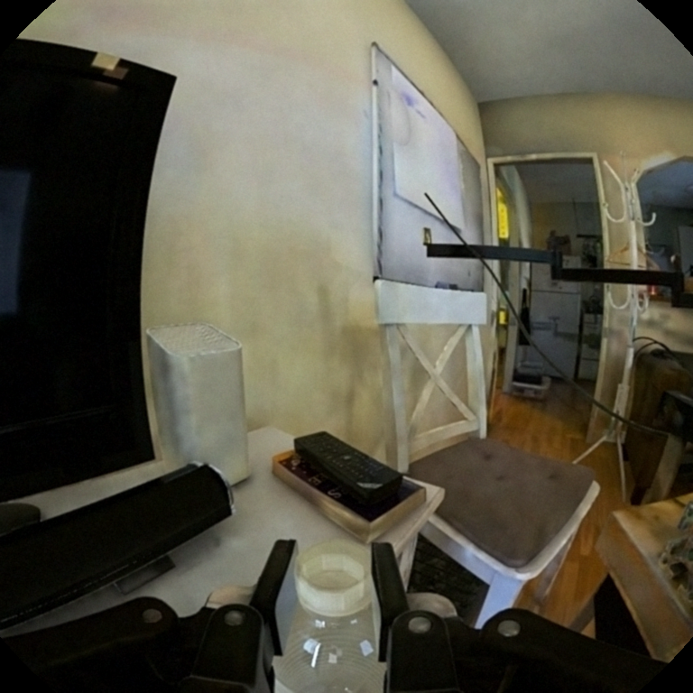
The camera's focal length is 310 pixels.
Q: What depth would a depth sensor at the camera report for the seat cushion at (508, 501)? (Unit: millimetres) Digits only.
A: 536
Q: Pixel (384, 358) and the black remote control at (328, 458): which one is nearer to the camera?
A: black remote control at (328, 458)
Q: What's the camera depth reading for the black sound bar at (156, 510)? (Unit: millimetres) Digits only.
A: 212
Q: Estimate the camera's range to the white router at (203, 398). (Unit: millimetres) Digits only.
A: 327
